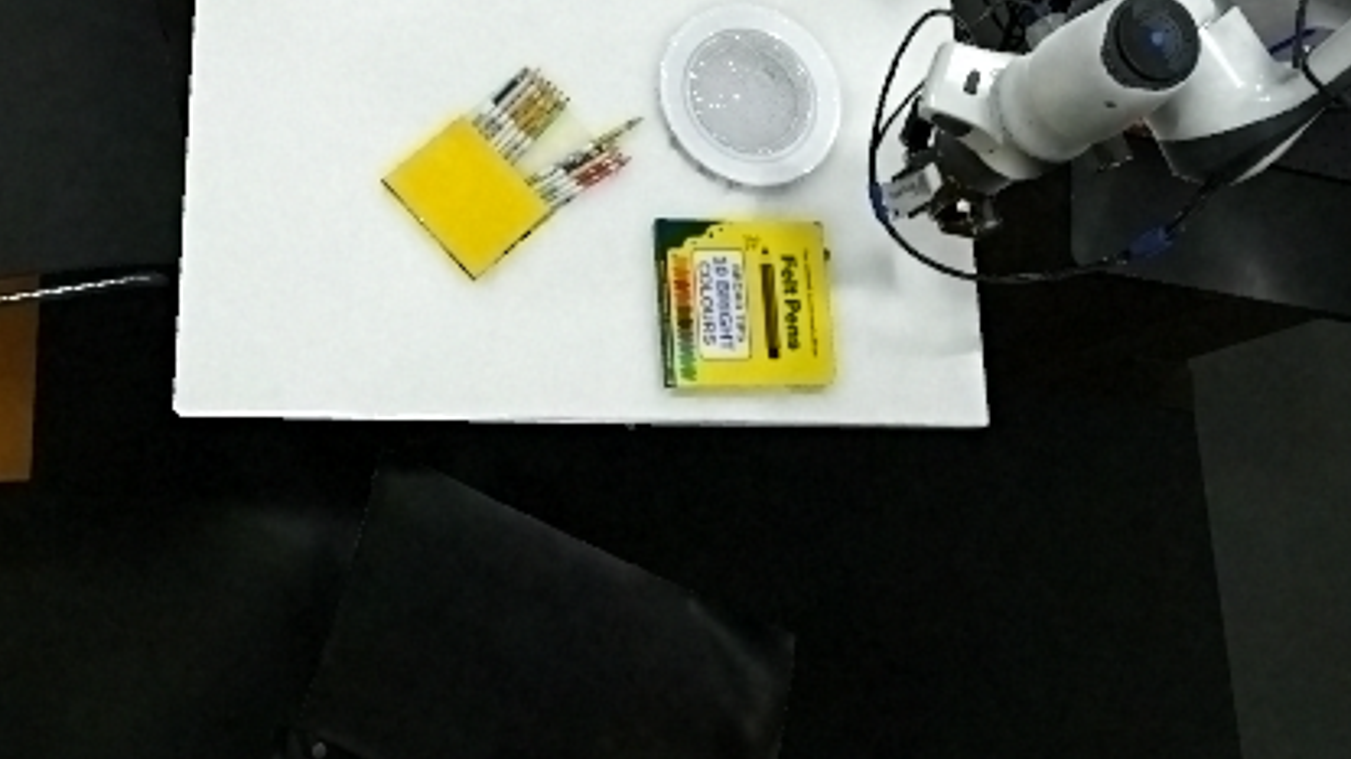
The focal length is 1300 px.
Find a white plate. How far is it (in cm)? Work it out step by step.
Position in the image: (708, 24)
Endpoints: (708, 9), (794, 182)
Apparent size = √((794 − 708)² + (182 − 9)²) = 193 px
Real size ≈ 19.1 cm
Distance = focal length × real size ÷ apparent size = 1300 × 19.1 ÷ 193 = 128.7 cm
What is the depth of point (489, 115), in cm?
119.7
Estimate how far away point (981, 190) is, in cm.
108.4
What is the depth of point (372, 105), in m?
1.176
